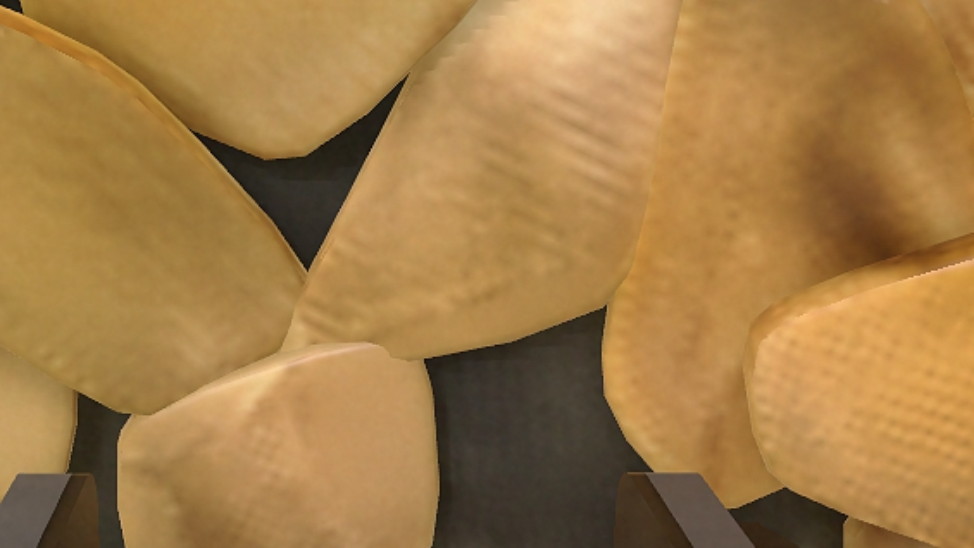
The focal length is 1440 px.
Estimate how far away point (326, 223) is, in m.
0.164
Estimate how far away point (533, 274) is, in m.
0.153
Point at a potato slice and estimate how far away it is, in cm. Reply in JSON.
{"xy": [245, 481], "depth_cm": 16.6}
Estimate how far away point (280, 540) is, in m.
0.169
